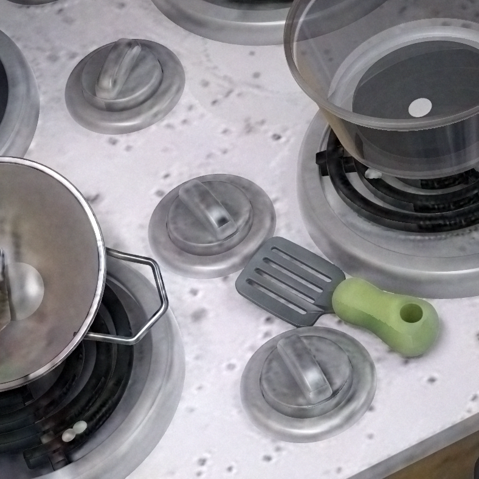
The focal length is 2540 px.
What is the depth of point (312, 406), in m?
0.990
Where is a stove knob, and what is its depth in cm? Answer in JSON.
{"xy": [125, 62], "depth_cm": 112.2}
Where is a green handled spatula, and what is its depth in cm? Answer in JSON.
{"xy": [373, 304], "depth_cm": 100.5}
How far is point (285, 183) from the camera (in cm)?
108.1
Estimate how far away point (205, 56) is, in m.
1.139
